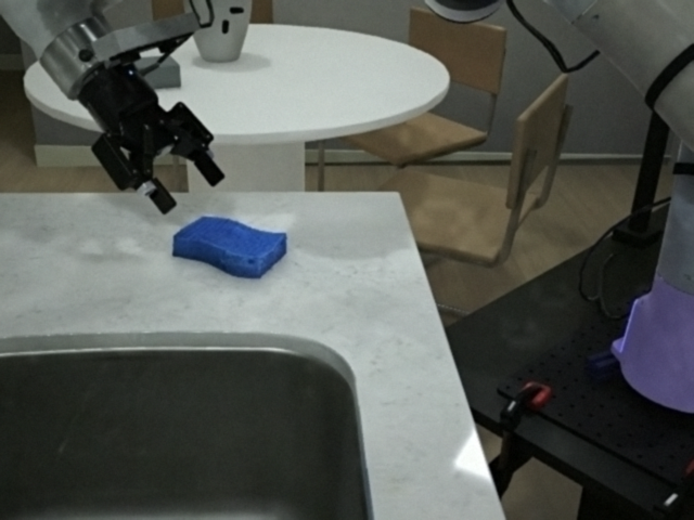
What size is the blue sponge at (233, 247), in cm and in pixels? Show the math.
True size ~ 11.9 cm
Edge pixels: (176, 234), (279, 259)
Size in the image = sqrt((279 - 176)**2 + (259 - 234)**2) = 106 px
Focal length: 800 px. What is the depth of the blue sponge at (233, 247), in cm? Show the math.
Distance = focal length * true size / size in the image = 800 * 11.9 / 106 = 89.8 cm
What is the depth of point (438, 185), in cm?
236.1
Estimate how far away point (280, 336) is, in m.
0.778
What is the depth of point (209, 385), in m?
0.800
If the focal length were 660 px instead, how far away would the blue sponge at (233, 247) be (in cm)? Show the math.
Distance = focal length * true size / size in the image = 660 * 11.9 / 106 = 74.1 cm
